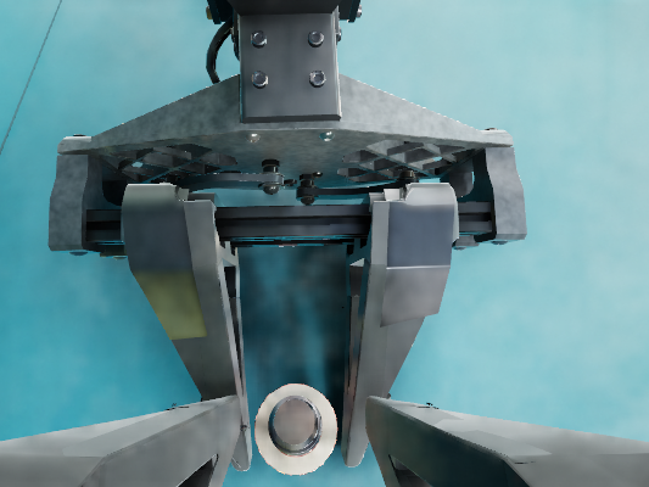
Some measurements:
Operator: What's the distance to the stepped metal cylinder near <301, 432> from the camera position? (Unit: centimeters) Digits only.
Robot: 9.0
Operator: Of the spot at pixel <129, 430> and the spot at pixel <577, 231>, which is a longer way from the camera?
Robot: spot at pixel <577, 231>
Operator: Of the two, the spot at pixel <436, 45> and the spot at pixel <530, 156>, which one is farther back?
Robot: spot at pixel <436, 45>
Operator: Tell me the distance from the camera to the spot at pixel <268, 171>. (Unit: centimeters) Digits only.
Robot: 13.5
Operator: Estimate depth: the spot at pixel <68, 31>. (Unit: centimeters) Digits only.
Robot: 24.9
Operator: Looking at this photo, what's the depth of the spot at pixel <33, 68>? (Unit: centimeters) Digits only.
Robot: 23.1
